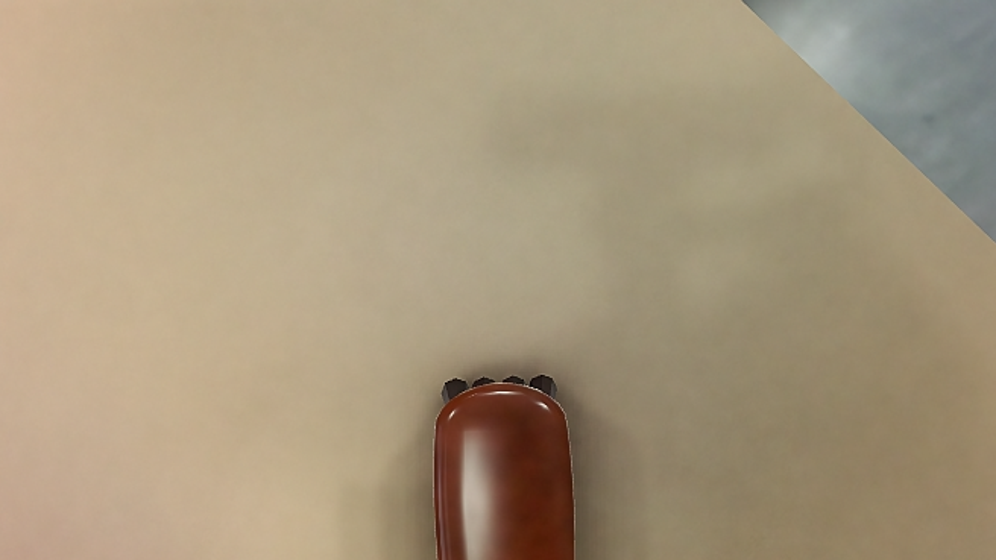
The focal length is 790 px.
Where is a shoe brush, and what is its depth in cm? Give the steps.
Location: (483, 448)
Opposite edges: (434, 518), (575, 514)
Size in the image = √((575 - 434)² + (518 - 514)²) = 141 px
True size ≈ 3.4 cm
Depth = focal length · true size / size in the image = 790 · 3.4 / 141 = 19.0 cm
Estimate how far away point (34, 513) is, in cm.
21.7
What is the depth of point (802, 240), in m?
0.222
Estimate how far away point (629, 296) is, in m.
0.221
